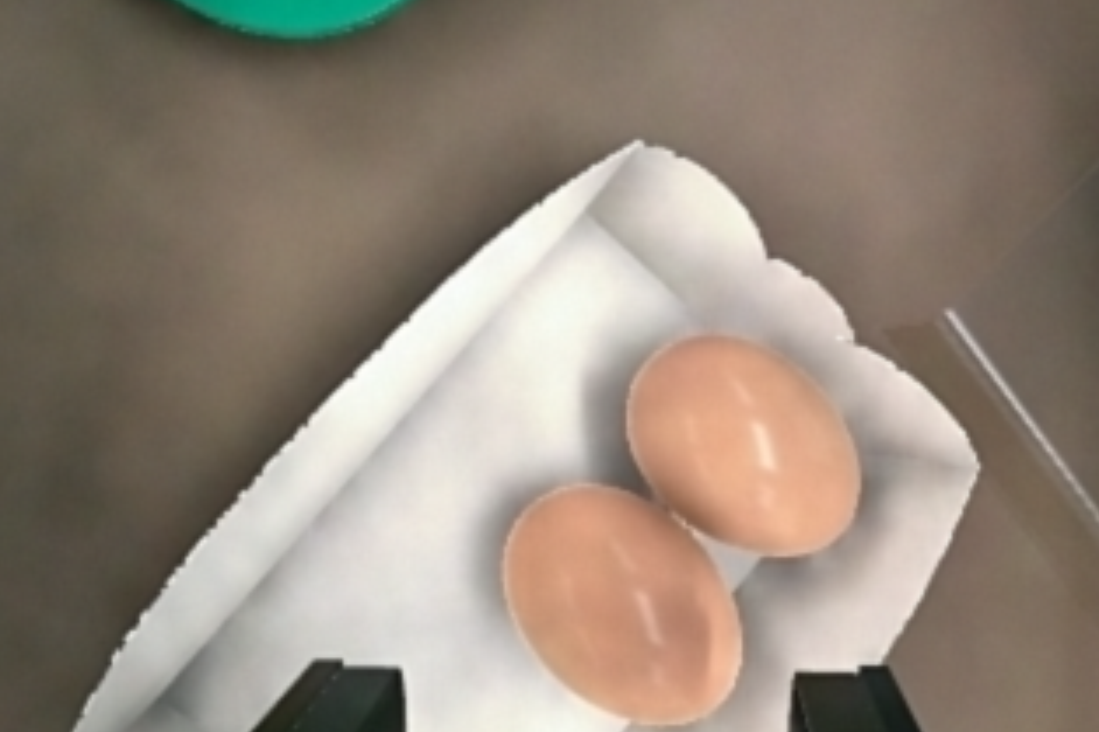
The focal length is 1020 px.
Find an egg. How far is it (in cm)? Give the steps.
Pixel: (663, 656)
Edges: (525, 508), (720, 703)
Apparent span = √((720 − 525)² + (703 − 508)²) = 276 px
Real span ≈ 5.8 cm
Distance = focal length × real span / apparent span = 1020 × 5.8 / 276 = 21.4 cm
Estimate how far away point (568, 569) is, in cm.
20.0
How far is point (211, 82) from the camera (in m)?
0.215
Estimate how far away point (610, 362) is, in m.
0.239
